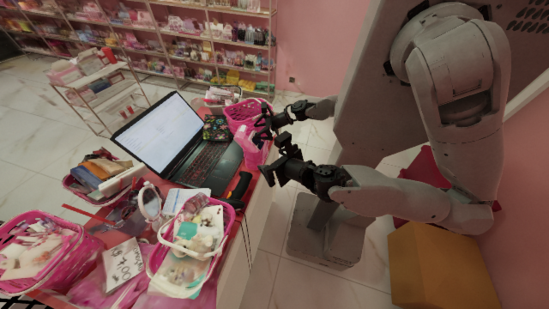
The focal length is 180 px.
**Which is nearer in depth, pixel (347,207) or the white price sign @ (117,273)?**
pixel (347,207)

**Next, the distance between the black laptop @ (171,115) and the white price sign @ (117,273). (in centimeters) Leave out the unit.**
60.3

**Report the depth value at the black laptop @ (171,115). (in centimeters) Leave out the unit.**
81.4

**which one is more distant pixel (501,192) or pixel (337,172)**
pixel (501,192)

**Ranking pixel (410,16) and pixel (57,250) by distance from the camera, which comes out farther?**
pixel (57,250)

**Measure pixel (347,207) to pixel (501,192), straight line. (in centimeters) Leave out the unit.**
162.4

